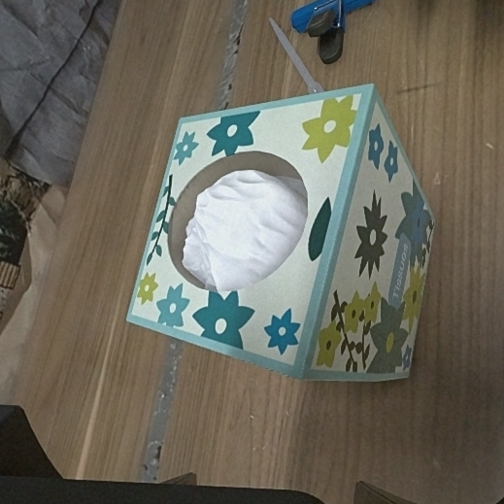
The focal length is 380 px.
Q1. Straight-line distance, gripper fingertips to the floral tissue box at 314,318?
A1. 6.8 cm.

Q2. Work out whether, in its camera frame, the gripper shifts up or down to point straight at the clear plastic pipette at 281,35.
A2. Up.

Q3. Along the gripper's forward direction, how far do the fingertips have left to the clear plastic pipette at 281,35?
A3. 30.7 cm.

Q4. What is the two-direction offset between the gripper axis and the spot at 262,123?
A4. Left 0.8 cm, up 12.9 cm.

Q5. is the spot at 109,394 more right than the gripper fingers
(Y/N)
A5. N.

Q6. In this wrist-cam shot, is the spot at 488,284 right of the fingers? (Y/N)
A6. Y.

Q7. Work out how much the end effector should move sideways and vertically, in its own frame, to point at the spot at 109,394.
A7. Left 17.1 cm, down 12.3 cm.

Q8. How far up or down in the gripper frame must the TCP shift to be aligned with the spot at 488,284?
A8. Up 4.2 cm.

